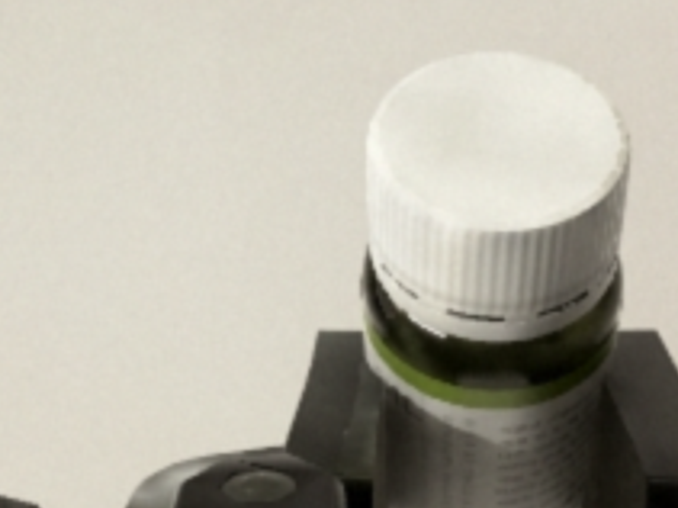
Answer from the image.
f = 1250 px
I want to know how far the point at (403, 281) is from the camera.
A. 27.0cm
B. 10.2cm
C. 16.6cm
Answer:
B
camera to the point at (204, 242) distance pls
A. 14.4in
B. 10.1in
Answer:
B
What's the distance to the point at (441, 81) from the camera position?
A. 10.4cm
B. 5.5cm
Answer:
A
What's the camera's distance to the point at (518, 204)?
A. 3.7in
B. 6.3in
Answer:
A
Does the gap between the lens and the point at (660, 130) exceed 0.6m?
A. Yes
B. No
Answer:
B
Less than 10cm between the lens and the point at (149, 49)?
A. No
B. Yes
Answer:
A
